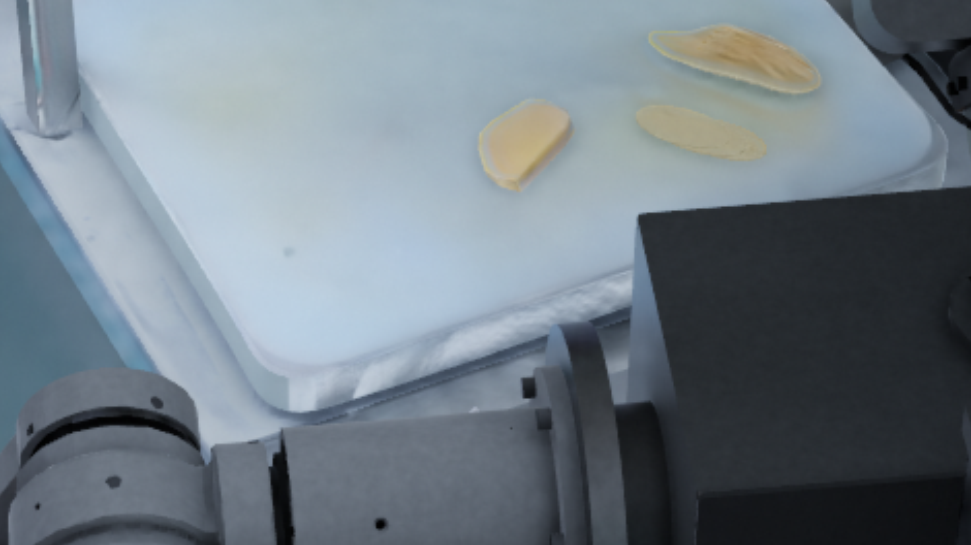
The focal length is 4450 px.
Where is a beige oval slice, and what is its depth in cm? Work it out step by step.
Pixel: (691, 122)
Endpoints: (636, 112), (764, 155)
Span in the image = sqrt((764 - 636)^2 + (155 - 112)^2) = 135 px
Actual span: about 7.3 cm
Distance = focal length * actual span / span in the image = 4450 * 7.3 / 135 = 240.6 cm
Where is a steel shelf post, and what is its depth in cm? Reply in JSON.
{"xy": [54, 85], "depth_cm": 243.1}
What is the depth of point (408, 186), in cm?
236.3
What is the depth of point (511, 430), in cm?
198.2
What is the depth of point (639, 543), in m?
1.973
